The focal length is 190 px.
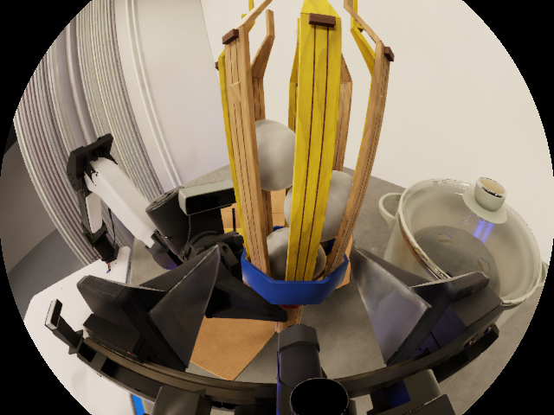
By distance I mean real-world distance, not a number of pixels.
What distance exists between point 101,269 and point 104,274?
4.3 centimetres

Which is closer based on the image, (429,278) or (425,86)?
(429,278)

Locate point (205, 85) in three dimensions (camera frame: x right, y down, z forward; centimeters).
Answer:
(-56.4, -96.8, 123.0)

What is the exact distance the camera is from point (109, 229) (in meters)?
1.185

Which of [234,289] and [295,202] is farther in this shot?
[234,289]

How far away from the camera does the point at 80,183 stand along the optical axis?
218 mm

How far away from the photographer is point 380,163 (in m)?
0.522

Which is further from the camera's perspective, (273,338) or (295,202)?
(273,338)

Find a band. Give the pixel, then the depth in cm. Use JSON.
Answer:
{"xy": [288, 293], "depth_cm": 8.6}

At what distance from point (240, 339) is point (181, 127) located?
1.511 m

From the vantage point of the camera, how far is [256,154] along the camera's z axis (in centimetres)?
6.6

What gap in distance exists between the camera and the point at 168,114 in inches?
46.34

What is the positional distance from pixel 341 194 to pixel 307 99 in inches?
1.73

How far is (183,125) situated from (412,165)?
1.485 meters

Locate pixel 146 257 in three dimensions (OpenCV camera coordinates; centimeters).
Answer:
(-36.3, 13.9, 43.8)

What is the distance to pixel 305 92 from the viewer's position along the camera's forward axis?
5.0cm

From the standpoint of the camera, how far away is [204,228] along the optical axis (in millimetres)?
216

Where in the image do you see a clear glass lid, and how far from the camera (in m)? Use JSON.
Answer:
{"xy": [435, 230], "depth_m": 0.145}

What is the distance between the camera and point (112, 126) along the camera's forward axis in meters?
0.962
